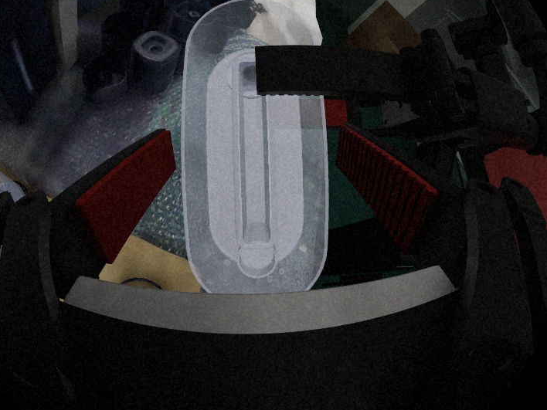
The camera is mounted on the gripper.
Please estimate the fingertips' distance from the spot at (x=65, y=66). 0.437 m
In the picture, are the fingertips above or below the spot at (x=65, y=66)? below
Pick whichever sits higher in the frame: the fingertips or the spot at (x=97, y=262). the fingertips
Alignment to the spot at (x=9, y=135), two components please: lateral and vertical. left: 0.407 m, then up: 0.007 m
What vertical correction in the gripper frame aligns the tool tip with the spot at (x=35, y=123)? up: 0.012 m
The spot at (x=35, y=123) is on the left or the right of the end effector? left
